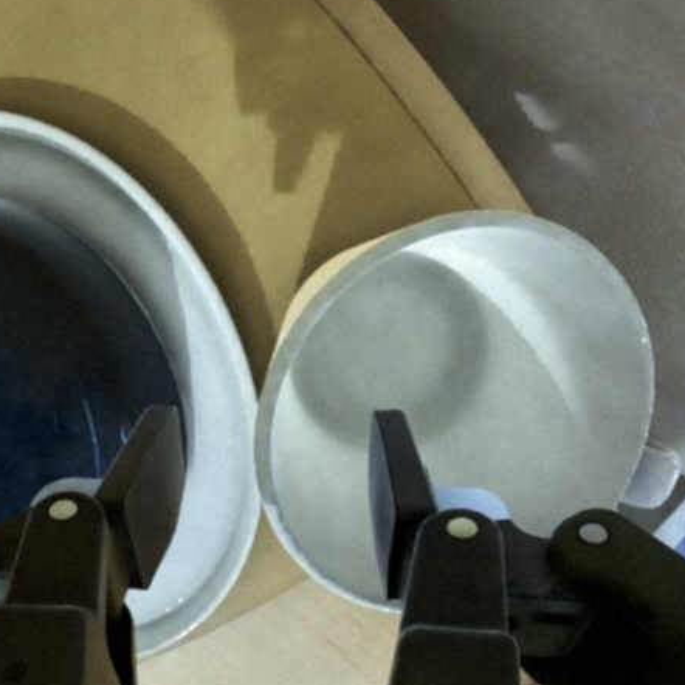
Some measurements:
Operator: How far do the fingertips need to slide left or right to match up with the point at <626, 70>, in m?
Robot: For the point at <626, 70>: 0.164 m right.
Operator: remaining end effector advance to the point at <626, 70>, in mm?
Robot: Around 107 mm to go.
